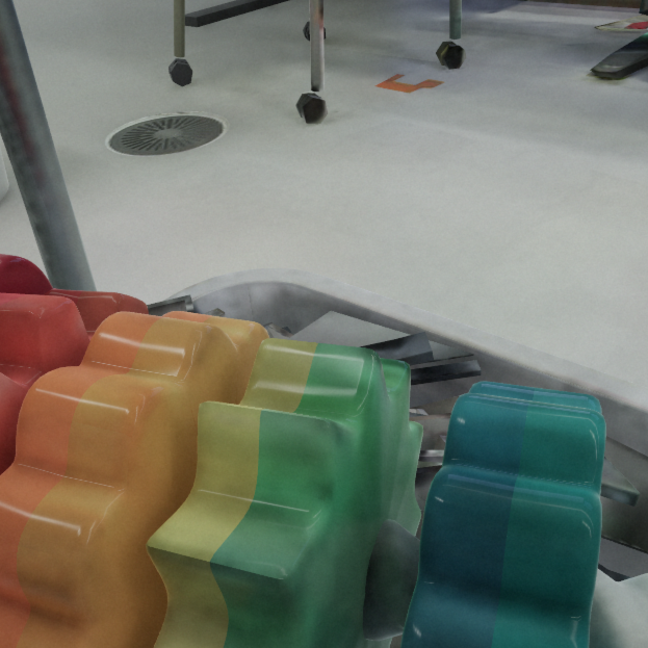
Of point [17, 494] and point [400, 150], the more distant from the viewpoint is point [400, 150].
Along the camera's viewing axis, the stacking gear @ [261, 488] is 14.2 centimeters out.
From the viewpoint of this photo, point [535, 183] is 110.9 centimeters away.
From the look of it, point [643, 353] is 74.4 centimeters from the camera.
Point [326, 85] is at a depth of 162.0 centimeters.
The estimated depth of point [532, 380] from the camera is 29.7 centimeters.
The distance from the camera to point [68, 520] is 13.5 centimeters.
